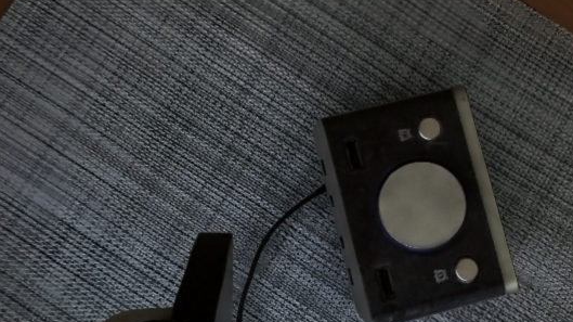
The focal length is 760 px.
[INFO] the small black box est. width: 8 centimetres.
